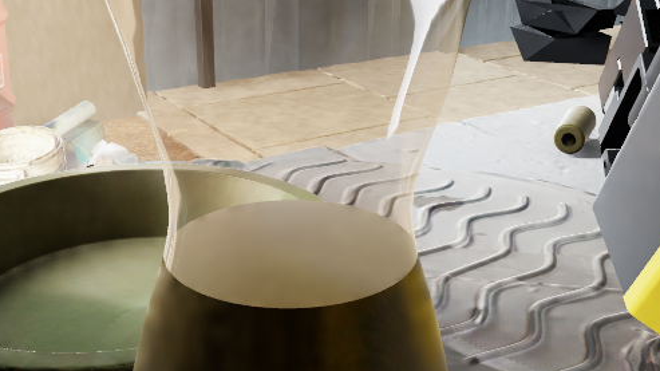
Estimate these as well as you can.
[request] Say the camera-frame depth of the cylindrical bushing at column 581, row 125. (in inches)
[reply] 17.1 in
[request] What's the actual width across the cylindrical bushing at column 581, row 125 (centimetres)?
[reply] 1.5 cm
